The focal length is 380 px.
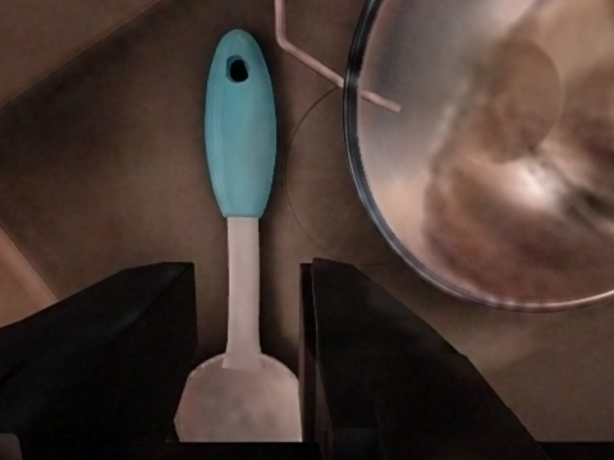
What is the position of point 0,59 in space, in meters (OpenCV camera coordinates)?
(-0.072, -0.040, 0.082)

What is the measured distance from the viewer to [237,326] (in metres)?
0.114

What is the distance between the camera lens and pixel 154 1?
9.2 centimetres

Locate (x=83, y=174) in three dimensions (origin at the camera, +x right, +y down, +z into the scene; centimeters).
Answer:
(-6.6, -1.6, 10.6)

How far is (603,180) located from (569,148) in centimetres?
1.2

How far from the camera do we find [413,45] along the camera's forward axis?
95 mm

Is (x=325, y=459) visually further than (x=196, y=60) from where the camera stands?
No

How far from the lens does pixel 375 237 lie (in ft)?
0.388

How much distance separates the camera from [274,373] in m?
0.124

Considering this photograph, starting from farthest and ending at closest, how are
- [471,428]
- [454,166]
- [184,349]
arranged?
[454,166]
[184,349]
[471,428]

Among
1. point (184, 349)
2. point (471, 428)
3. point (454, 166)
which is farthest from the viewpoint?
point (454, 166)

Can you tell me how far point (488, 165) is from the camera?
0.113 meters

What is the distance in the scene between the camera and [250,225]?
0.351 feet

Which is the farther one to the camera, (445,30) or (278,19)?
(445,30)

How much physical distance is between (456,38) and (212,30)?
2.54 inches

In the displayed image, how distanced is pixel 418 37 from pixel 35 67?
99mm

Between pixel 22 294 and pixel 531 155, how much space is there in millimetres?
153

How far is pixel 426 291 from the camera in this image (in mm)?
125

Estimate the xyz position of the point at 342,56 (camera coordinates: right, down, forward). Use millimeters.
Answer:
(9, -48, 103)

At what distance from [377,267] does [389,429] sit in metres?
0.093

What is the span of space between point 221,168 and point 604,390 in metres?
0.118

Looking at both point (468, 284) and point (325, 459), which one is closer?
point (325, 459)

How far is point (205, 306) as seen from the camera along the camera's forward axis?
120 millimetres
